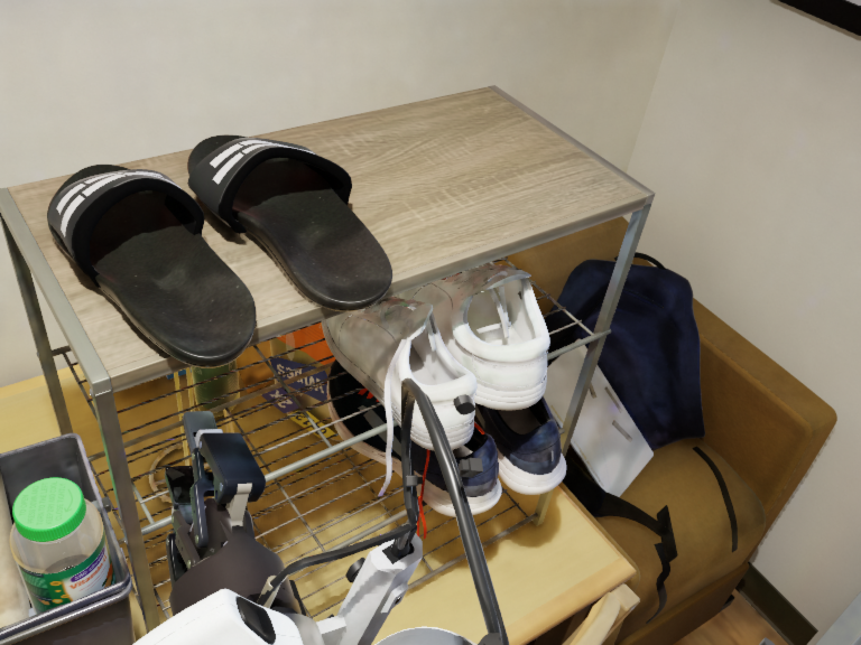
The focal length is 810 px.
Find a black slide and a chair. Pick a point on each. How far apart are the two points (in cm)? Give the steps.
Black slide: pixel (259, 173), depth ≈ 82.1 cm
Chair: pixel (602, 617), depth ≈ 110.3 cm
Gap across the image ≈ 68.5 cm
Depth gap = 110.3 − 82.1 = 28.2 cm
Total distance = √(gap across the image² + depth gap²) = √(68.5² + 28.2²) = 74.1 cm
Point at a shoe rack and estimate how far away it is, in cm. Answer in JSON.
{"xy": [510, 161], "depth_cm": 93.6}
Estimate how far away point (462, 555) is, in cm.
123.6
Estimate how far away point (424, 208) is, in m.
0.84
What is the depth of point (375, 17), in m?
1.39
